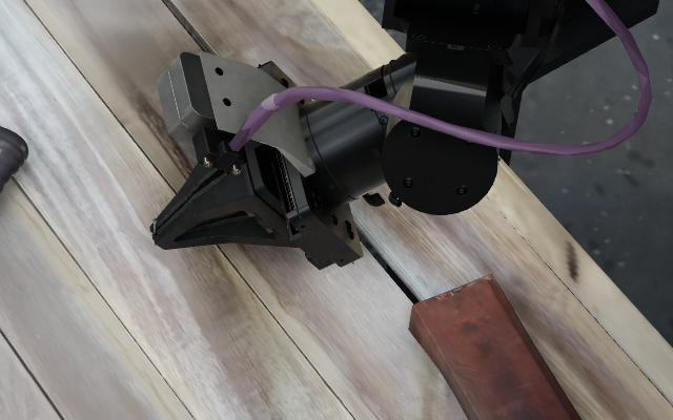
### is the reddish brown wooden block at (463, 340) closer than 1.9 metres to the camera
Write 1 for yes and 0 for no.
1

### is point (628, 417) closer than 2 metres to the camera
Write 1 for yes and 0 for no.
1

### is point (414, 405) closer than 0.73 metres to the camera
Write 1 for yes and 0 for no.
0

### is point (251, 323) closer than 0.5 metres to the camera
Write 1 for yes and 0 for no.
0

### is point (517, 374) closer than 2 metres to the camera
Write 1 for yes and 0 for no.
1

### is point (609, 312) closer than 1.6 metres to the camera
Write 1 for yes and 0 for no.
1

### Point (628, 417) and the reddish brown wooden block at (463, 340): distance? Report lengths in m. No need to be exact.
0.10 metres

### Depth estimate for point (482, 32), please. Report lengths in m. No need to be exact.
1.12 metres

